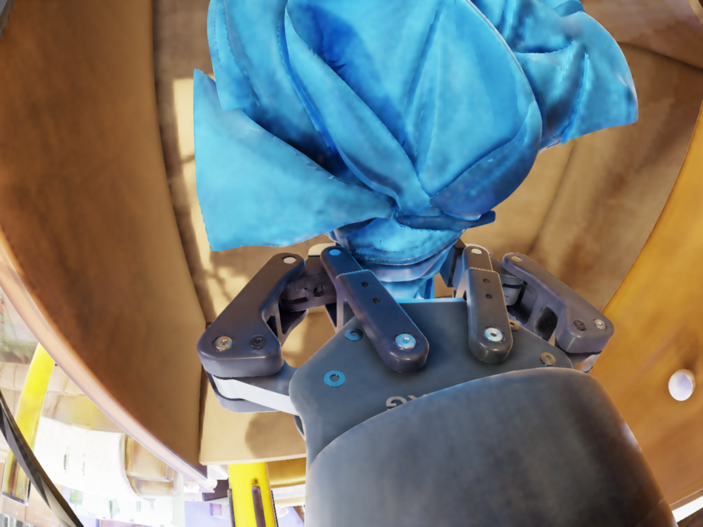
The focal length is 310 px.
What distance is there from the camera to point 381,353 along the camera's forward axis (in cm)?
7.7

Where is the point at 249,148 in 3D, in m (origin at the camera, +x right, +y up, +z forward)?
(-0.025, 0.028, 0.070)

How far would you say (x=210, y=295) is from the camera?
0.855ft

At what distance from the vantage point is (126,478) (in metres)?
0.825

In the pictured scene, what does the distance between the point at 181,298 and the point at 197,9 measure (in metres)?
0.198

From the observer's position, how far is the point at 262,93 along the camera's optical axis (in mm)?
67

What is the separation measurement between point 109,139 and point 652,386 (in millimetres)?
284

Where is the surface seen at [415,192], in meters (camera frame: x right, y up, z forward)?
(0.020, 0.022, 0.095)

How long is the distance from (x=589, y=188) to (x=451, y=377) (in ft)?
0.933

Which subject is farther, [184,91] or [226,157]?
[184,91]

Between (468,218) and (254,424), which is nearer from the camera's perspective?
(468,218)

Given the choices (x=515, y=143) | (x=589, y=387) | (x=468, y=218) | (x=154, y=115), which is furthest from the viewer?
(x=154, y=115)

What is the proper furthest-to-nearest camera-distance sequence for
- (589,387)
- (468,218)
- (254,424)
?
(254,424), (468,218), (589,387)

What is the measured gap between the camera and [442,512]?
2.8 cm

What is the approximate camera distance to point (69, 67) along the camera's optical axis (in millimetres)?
62

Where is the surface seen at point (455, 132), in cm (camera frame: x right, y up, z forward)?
(2.7, 3.4, 7.3)

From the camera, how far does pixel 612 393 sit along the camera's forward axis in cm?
12.2

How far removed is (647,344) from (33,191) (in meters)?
0.254

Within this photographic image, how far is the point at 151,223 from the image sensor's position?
159 mm

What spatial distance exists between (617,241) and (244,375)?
308mm

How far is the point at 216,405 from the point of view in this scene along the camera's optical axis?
0.216m

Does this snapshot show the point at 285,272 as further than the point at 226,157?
Yes

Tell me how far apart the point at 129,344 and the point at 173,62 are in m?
0.161
